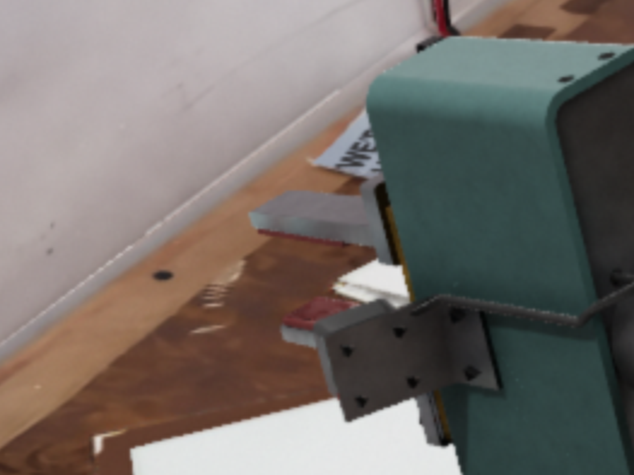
point x=266, y=341 distance to camera: 1.47 metres
point x=276, y=379 camera depth: 1.44 metres
point x=606, y=13 observed depth: 1.73 metres
point x=153, y=25 distance from viewpoint: 1.54 metres
closer to viewer point x=512, y=285 vs point x=174, y=104: Point x=512, y=285
